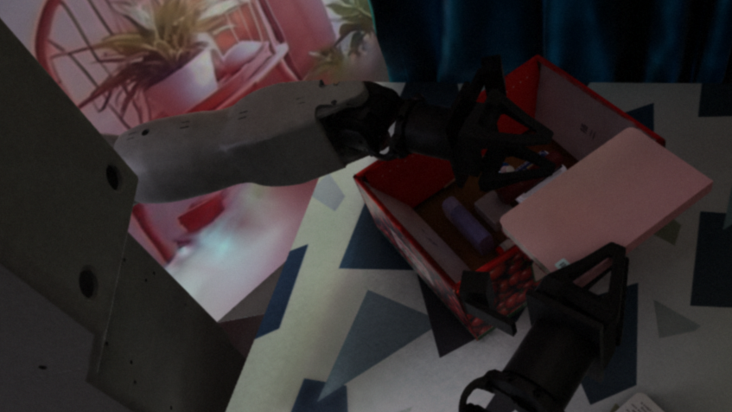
Checking: how far is the lavender tube at 480,241 from my camera right now, in cm? Roughly is fine. 84
Please tell me the depth of the surface at 201,310 as seen from the camera. Give it in cm. Roughly is fine. 91
Let me know the depth of the surface at 601,202. Give it in cm. Roughly is fine. 63
Less than 40cm between the lens and the surface at 169,119? (yes/no) No
